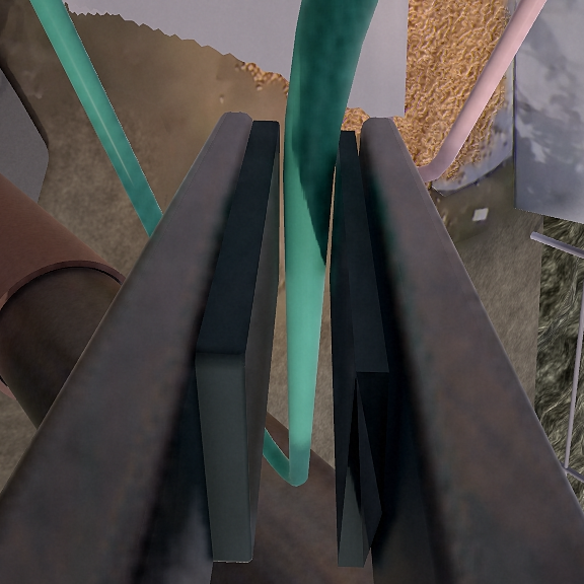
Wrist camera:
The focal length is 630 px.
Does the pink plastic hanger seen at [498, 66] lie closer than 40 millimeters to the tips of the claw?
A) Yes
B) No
B)
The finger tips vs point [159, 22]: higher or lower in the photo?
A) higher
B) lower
B)
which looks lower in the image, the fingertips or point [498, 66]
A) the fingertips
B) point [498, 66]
A)
